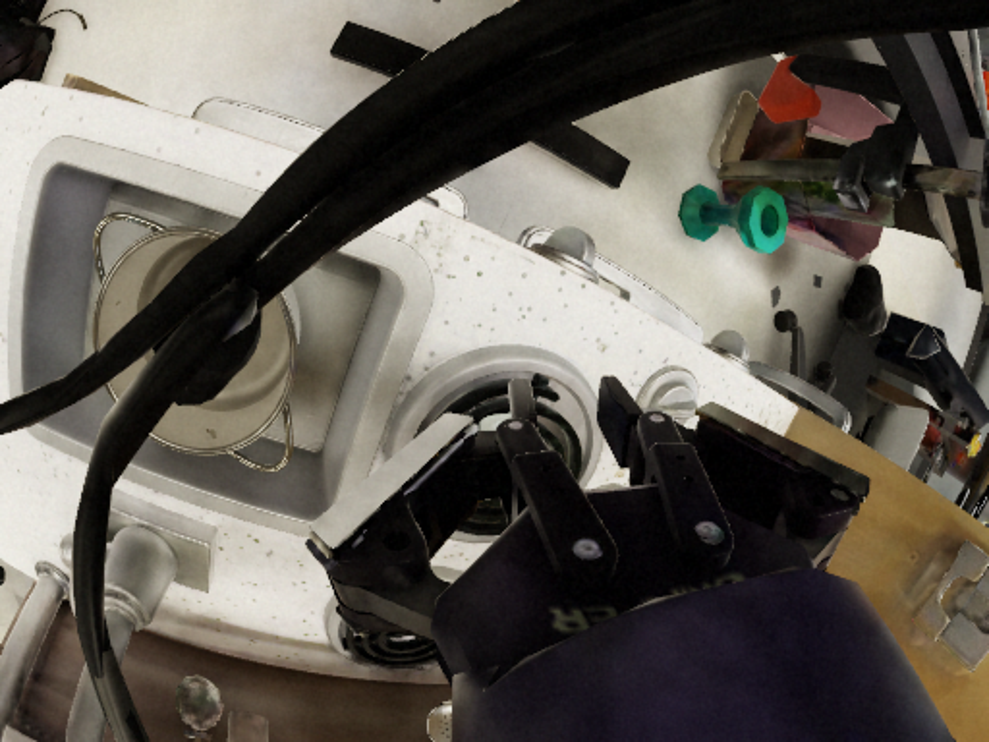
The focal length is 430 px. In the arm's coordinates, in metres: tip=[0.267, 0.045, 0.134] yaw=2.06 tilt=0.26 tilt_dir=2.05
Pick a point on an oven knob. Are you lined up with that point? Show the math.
Oven knob: at (570, 250)
Where the gripper would land: (517, 351)
Gap right in the picture ≈ 0.055 m
Gap up in the picture ≈ 0.046 m
Picture right, in the arm's axes = (cos(yaw), sin(yaw)) = (cos(2.06), sin(2.06)) = (-0.470, 0.883)
Picture up, in the arm's axes = (-sin(yaw), cos(yaw)) = (-0.883, -0.470)
Move = gap right × picture right + gap up × picture up = 0.055 × (-0.470, 0.883) + 0.046 × (-0.883, -0.470) = (-0.066, 0.027) m
Goal = tip + move = (0.267, 0.045) + (-0.066, 0.027) = (0.201, 0.072) m
Length of the move = √((-0.066)² + 0.027²) = 0.071 m
Lined up (within 0.02 m)? 0.071 ≥ 0.02, so no
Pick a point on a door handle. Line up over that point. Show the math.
Door handle: at (785, 381)
Where the gripper would land: (517, 351)
Gap right in the picture ≈ 0.339 m
Gap up in the picture ≈ -0.092 m
Picture right, in the arm's axes = (cos(yaw), sin(yaw)) = (cos(2.06), sin(2.06)) = (-0.470, 0.883)
Picture up, in the arm's axes = (-sin(yaw), cos(yaw)) = (-0.883, -0.470)
Move = gap right × picture right + gap up × picture up = 0.339 × (-0.470, 0.883) + (-0.092) × (-0.883, -0.470) = (-0.078, 0.343) m
Goal = tip + move = (0.267, 0.045) + (-0.078, 0.343) = (0.189, 0.388) m
Length of the move = √((-0.078)² + 0.343²) = 0.352 m
Lined up already (within 0.02 m)? 0.352 ≥ 0.02, so no
